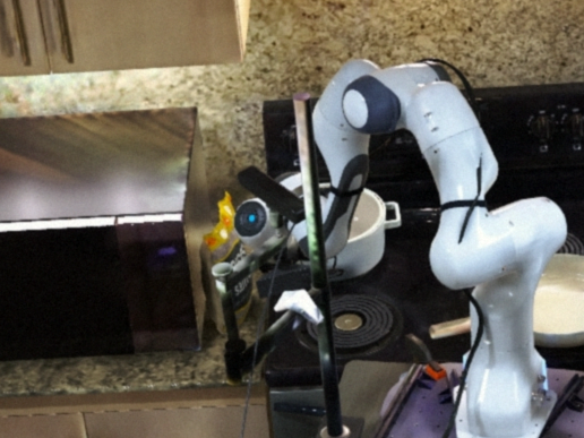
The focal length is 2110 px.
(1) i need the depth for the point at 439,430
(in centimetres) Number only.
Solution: 379
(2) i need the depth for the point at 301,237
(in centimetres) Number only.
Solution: 397
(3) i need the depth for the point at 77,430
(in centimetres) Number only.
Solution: 452
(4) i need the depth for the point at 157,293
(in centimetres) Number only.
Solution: 440
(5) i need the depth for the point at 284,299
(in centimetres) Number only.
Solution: 359
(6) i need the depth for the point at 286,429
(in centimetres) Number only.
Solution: 437
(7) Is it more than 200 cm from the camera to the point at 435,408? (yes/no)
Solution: Yes
